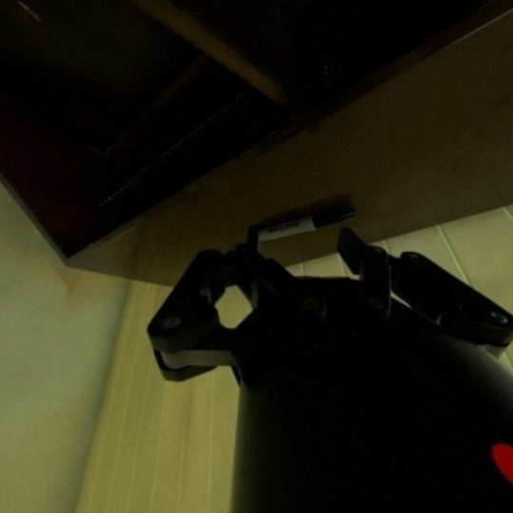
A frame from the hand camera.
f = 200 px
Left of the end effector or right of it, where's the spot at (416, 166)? right
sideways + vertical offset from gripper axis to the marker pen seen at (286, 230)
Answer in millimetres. 1 millimetre right; 33 millimetres down
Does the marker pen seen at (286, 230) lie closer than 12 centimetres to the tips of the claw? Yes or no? yes
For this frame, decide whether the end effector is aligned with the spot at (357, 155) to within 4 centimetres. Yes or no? no
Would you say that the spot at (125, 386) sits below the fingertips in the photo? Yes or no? yes
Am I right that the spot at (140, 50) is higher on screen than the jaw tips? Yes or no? yes
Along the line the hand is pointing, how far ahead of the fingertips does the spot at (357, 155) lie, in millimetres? around 36 millimetres
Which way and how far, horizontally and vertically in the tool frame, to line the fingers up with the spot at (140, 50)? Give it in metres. 0.202 metres left and 0.188 metres up
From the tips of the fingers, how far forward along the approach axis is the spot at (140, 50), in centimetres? around 24.4 centimetres
